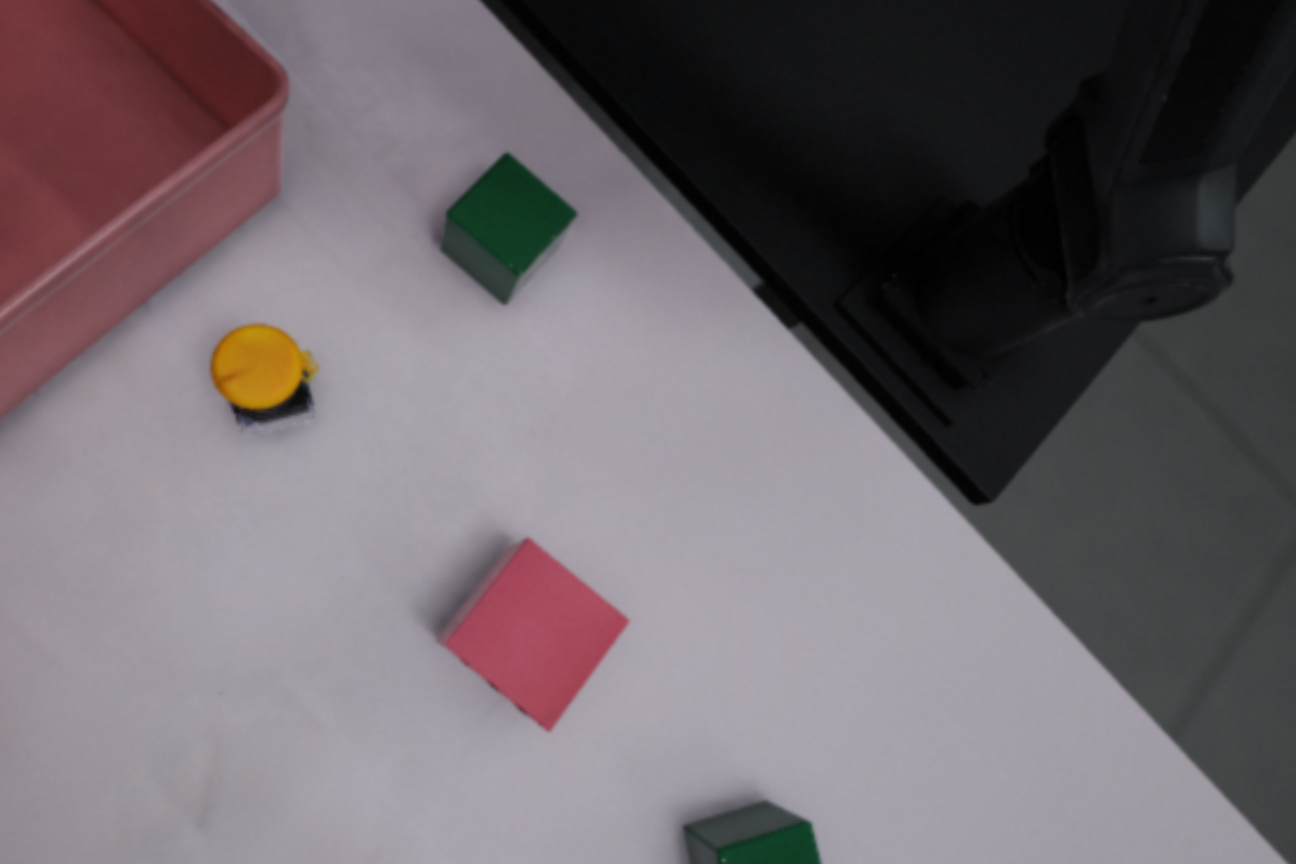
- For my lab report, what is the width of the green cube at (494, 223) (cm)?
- ~5.7 cm
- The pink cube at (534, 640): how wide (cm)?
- ~7.0 cm
